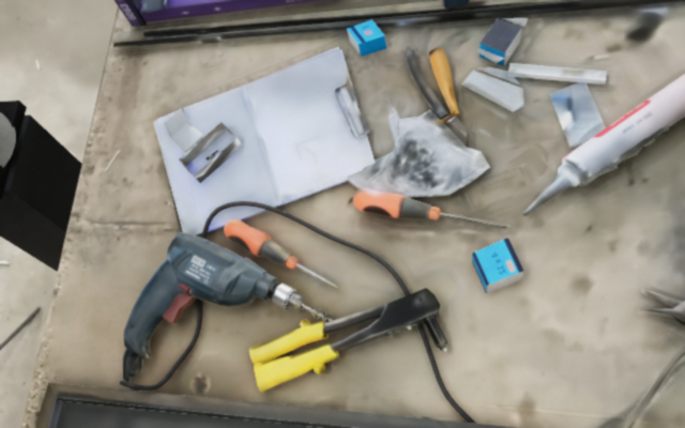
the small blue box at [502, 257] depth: 35.1 inches
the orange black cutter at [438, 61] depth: 41.1 inches
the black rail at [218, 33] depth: 45.1 inches
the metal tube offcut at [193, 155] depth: 41.3 inches
